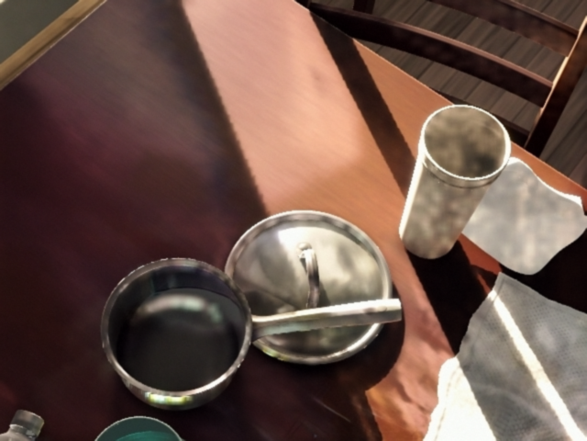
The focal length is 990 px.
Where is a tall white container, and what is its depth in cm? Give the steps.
Pixel: (435, 200)
Opposite edges: (416, 160), (479, 202)
Size in pixels = √((479 − 416)² + (202 − 160)²) = 76 px
Physical size ≈ 8.0 cm
Depth = focal length × physical size / size in pixels = 990 × 8.0 / 76 = 104.2 cm
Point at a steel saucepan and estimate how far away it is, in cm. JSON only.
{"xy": [153, 314], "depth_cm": 110.0}
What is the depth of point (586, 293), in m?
1.166
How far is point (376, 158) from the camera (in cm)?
123.4
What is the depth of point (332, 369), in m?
1.091
